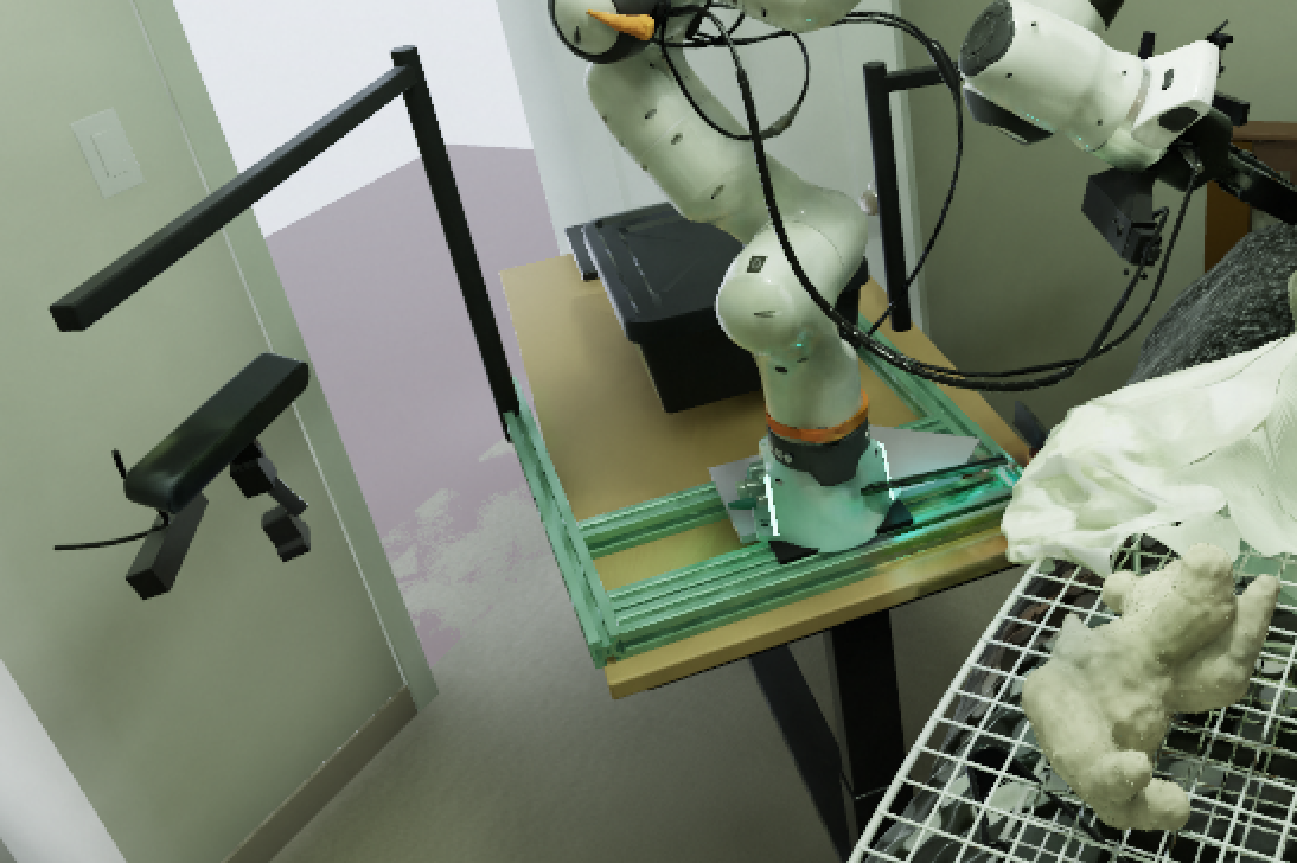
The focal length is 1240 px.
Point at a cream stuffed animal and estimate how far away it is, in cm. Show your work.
Position in the image: (1106, 695)
Edges: (1084, 801), (1202, 540)
Apparent size = √((1202 - 1084)² + (801 - 540)²) = 286 px
Real size ≈ 15.9 cm
Distance from the camera = focal length · real size / apparent size = 1240 · 15.9 / 286 = 68.9 cm
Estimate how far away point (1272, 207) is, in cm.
103.7
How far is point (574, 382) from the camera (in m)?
1.944
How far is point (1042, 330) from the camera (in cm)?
276.0
